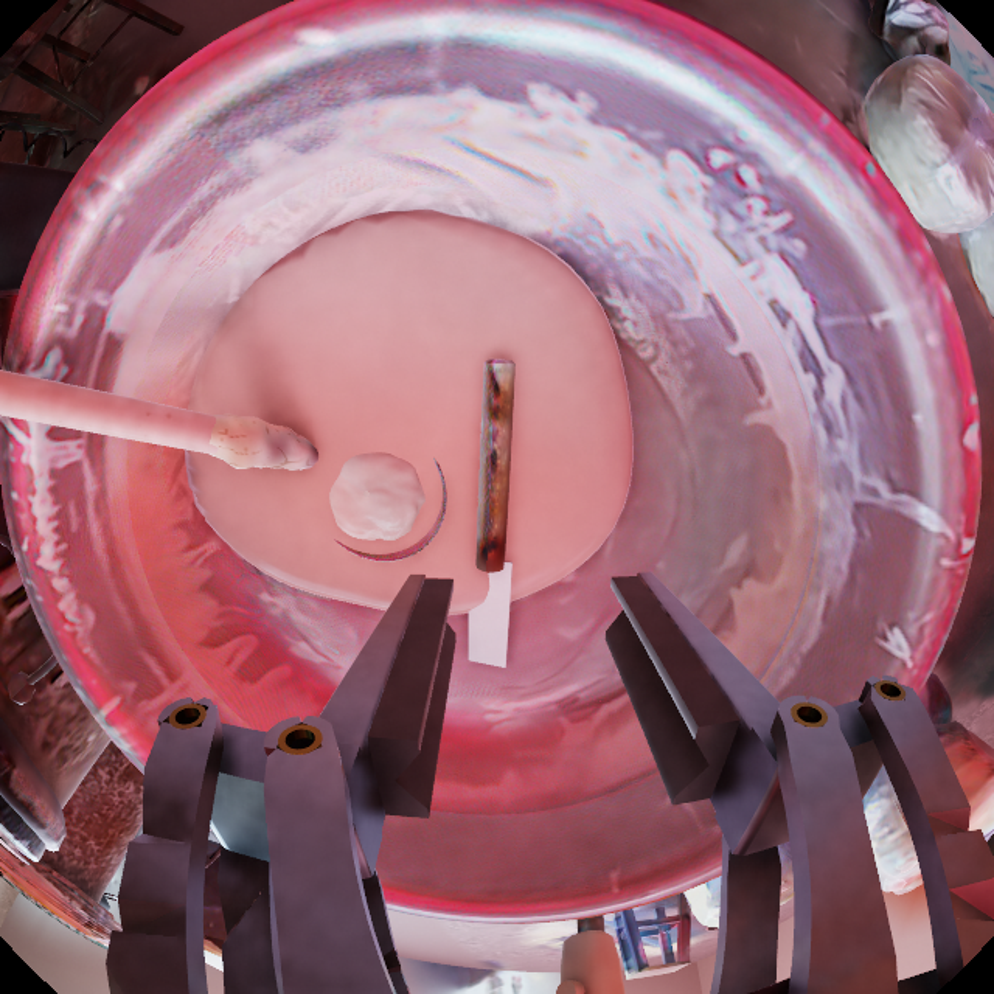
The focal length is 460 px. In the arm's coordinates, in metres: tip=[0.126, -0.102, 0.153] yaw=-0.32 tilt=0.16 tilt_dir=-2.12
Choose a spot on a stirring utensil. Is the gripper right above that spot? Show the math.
Stirring utensil: at (56, 398)
Spot straight below the gripper: (522, 444)
Gap right in the picture: about -0.231 m
Gap up in the picture: about 0.065 m
Picture right, in the arm's axes = (cos(yaw), sin(yaw)) = (cos(-0.32), sin(-0.32)) = (0.949, -0.315)
Picture up, in the arm's axes = (-sin(yaw), cos(yaw)) = (0.315, 0.949)
Move = gap right * picture right + gap up * picture up = -0.231 * (0.949, -0.315) + 0.065 * (0.315, 0.949) = (-0.199, 0.134) m
Target = tip + move = (0.126, -0.102) + (-0.199, 0.134) = (-0.073, 0.032) m
Distance to move = sqrt((-0.199)^2 + 0.134^2) = 0.240 m
Lined up (within 0.02 m)? 0.240 >= 0.02, so no
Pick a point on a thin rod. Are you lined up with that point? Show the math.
Thin rod: at (493, 482)
Spot straight below the gripper: (522, 444)
Gap right in the picture: about -0.017 m
Gap up in the picture: about -0.021 m
Picture right, in the arm's axes = (cos(yaw), sin(yaw)) = (cos(-0.32), sin(-0.32)) = (0.949, -0.315)
Picture up, in the arm's axes = (-sin(yaw), cos(yaw)) = (0.315, 0.949)
Move = gap right * picture right + gap up * picture up = -0.017 * (0.949, -0.315) + (-0.021) * (0.315, 0.949) = (-0.023, -0.015) m
Target = tip + move = (0.126, -0.102) + (-0.023, -0.015) = (0.103, -0.117) m
Distance to move = sqrt((-0.023)^2 + (-0.015)^2) = 0.027 m
Lined up (within 0.02 m)? 0.027 >= 0.02, so no
